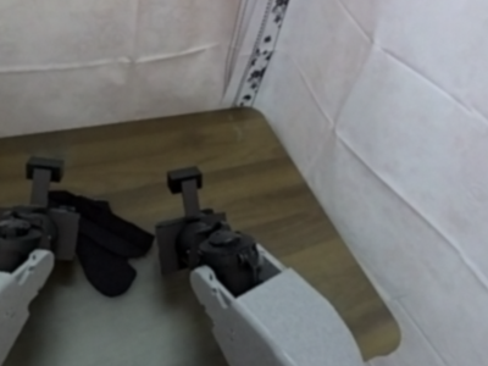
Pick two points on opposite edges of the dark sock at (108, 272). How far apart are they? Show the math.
Physical size ~ 9.9 cm
Endpoints: (76, 255), (131, 285)
Size in pixels = sqrt((131 - 76)**2 + (285 - 255)**2) = 63 px
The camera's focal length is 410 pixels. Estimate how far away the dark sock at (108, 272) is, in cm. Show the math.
Depth = focal length * physical size / size in pixels = 410 * 9.9 / 63 = 64.4 cm
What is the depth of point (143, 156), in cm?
81.3
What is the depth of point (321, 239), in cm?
79.5
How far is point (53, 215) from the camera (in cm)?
55.9
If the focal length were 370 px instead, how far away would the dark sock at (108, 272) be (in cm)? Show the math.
Depth = focal length * physical size / size in pixels = 370 * 9.9 / 63 = 58.1 cm
